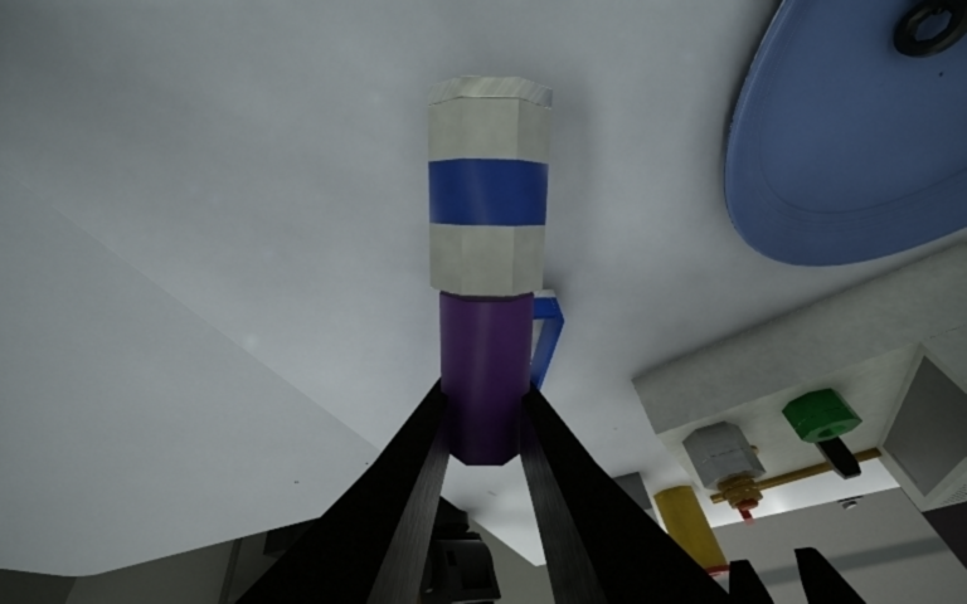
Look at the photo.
Which is closer to the hand's fingertips, the nut at 827,407 or the ring?

The ring

